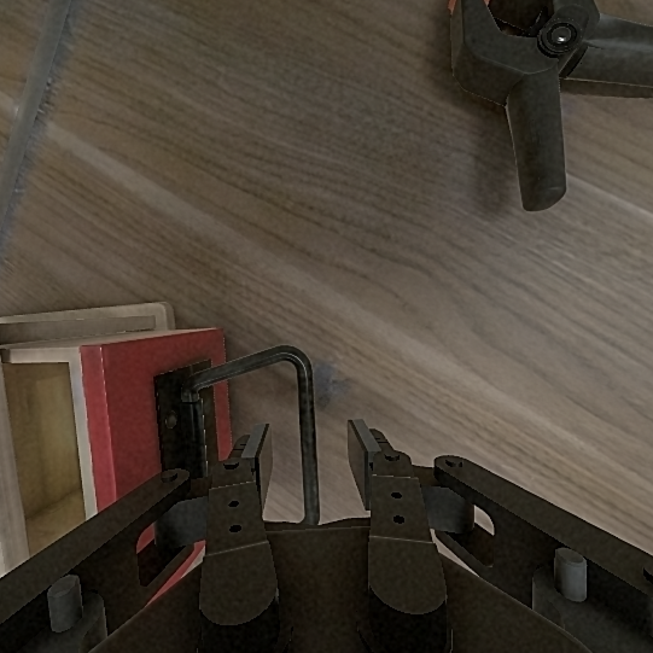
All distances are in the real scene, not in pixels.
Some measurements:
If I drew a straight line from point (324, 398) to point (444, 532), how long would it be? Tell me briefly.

The distance from point (324, 398) to point (444, 532) is 11 cm.

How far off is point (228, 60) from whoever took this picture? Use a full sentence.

Seen from the camera, point (228, 60) lies at a depth of 19 cm.

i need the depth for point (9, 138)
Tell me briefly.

The z-distance from the camera to point (9, 138) is 22 cm.

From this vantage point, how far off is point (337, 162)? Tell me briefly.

From the lens, point (337, 162) is about 19 cm away.

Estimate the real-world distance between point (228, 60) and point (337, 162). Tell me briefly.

Going straight from point (228, 60) to point (337, 162) covers 9 cm.

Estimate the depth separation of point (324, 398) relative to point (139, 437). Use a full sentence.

With point (139, 437) set to zero depth, point (324, 398) sits at 7 cm.

